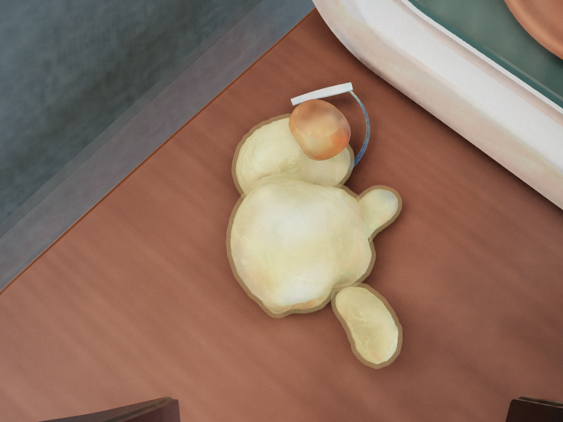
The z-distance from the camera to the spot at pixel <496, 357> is 19 centimetres.
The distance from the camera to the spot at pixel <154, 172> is 21 centimetres.
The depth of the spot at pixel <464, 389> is 19 centimetres.
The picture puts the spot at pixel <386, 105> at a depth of 22 centimetres.
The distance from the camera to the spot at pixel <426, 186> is 21 centimetres.
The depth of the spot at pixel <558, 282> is 20 centimetres.
